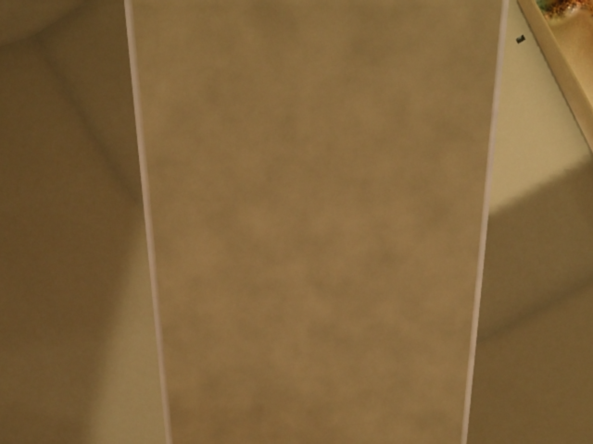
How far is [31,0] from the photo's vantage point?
27.0 centimetres

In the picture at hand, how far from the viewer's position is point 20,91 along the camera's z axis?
1.014 feet

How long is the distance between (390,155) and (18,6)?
0.773ft

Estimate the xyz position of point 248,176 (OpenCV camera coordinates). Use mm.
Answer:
(-3, -3, 61)

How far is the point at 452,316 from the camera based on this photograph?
6.4 centimetres

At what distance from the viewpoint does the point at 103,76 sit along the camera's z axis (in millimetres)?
328

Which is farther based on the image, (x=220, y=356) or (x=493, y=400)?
(x=493, y=400)

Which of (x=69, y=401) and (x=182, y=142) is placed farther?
(x=69, y=401)

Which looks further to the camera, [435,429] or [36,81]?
[36,81]

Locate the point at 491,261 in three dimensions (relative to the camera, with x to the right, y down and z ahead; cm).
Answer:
(7.7, 1.6, 34.0)

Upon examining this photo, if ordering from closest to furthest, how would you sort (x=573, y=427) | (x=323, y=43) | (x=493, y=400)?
(x=323, y=43) < (x=573, y=427) < (x=493, y=400)

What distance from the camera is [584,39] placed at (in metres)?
0.308

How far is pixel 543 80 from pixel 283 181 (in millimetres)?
290

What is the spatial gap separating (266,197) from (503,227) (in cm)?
28.9

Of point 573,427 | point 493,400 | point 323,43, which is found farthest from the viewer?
point 493,400

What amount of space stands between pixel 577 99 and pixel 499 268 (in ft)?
0.236

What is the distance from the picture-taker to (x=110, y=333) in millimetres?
300

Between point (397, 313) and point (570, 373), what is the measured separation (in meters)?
0.244

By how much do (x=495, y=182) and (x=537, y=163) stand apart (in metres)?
0.018

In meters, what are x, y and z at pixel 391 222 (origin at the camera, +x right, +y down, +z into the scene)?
(0.007, 0.000, 0.062)

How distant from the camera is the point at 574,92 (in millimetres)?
317

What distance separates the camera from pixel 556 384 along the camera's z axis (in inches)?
11.30

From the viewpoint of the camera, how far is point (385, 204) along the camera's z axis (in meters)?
0.061
